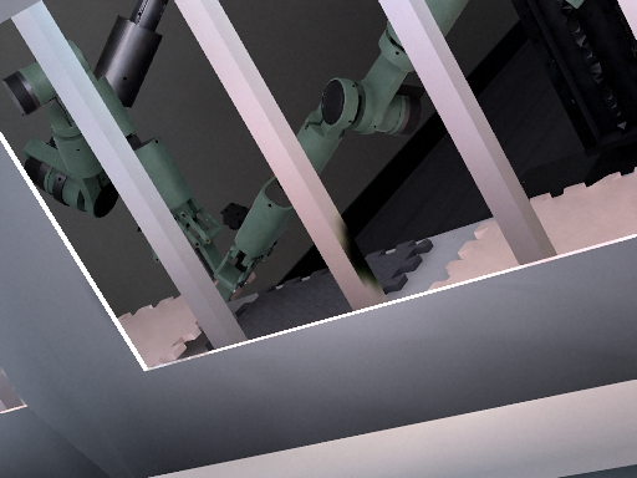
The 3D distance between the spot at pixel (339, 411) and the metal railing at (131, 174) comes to 31.1 centimeters.
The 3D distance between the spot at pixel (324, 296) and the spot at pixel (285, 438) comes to 96.0 centimeters.
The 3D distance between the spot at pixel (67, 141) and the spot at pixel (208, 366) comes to 119.7 centimeters.
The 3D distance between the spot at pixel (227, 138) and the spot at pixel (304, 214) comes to 270.8 centimeters.
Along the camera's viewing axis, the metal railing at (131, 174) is 89.7 centimeters out.
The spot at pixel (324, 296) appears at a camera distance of 163.5 centimeters.
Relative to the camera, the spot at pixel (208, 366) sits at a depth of 67.6 centimeters.
